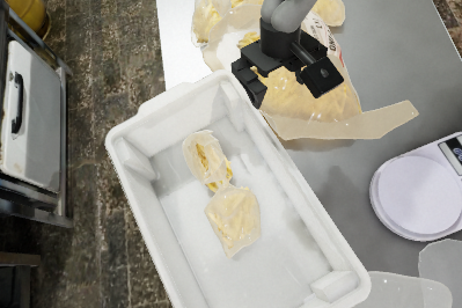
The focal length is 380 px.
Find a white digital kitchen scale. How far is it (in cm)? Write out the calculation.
Location: (454, 176)
Endpoints: (420, 147), (455, 231)
Span in the image = √((455 - 420)² + (231 - 147)²) = 91 px
Physical span ≈ 15.8 cm
Depth = focal length · physical span / span in the image = 380 · 15.8 / 91 = 66.0 cm
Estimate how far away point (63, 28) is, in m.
2.144
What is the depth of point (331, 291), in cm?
54.6
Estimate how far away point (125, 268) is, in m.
1.576
